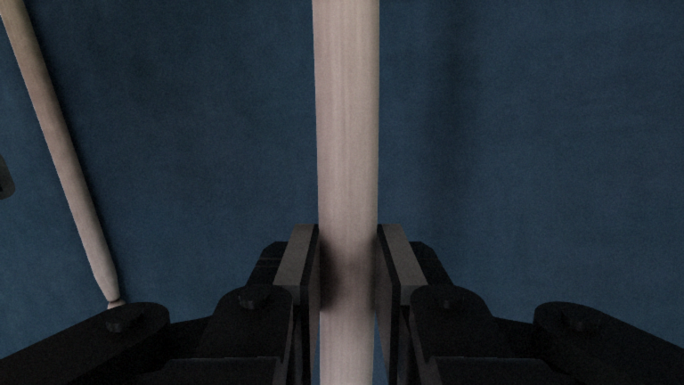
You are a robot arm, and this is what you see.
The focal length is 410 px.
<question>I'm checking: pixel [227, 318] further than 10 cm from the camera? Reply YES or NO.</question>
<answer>NO.</answer>
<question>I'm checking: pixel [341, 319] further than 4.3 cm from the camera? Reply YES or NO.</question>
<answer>YES.</answer>
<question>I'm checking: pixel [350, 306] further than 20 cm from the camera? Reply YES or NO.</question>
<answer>NO.</answer>
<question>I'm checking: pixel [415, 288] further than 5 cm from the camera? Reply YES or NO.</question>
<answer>YES.</answer>
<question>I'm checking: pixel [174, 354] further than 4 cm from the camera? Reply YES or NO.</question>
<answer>YES.</answer>
